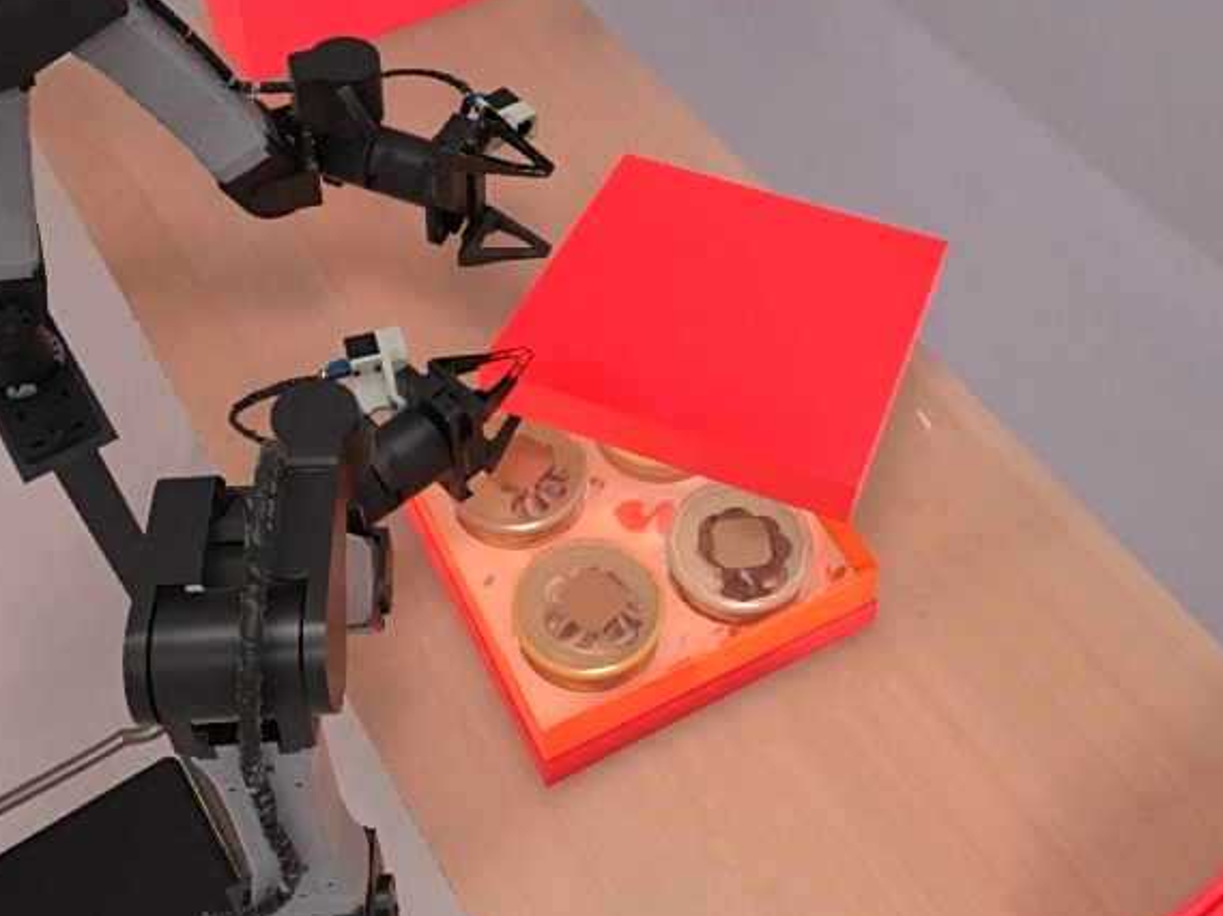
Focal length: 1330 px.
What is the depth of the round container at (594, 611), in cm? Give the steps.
Actual size ~ 11.1 cm
Opposite edges: (512, 610), (663, 610)
Size in the image = 663 - 512 = 151 px
Depth = focal length * actual size / size in the image = 1330 * 11.1 / 151 = 97.8 cm
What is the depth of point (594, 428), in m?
0.99
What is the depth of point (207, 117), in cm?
101.9
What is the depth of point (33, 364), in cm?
114.7
